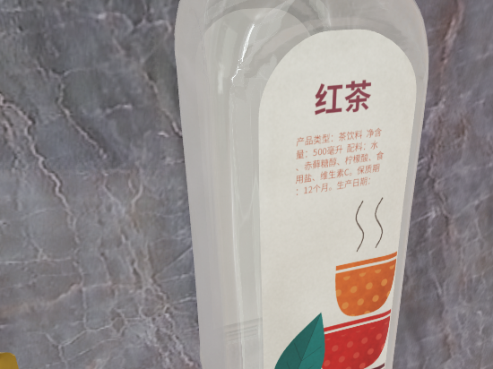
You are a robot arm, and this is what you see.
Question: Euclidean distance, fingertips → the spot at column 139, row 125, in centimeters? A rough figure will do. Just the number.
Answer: 10

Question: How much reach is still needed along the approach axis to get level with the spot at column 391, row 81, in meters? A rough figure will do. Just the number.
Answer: 0.05

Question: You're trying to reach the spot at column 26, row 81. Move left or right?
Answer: left

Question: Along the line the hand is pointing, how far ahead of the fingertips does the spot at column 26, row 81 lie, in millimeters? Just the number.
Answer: 74

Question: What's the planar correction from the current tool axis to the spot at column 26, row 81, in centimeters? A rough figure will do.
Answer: 8 to the left, 3 up

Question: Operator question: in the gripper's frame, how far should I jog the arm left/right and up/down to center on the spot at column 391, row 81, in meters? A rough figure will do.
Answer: 0.02 to the right, 0.04 up

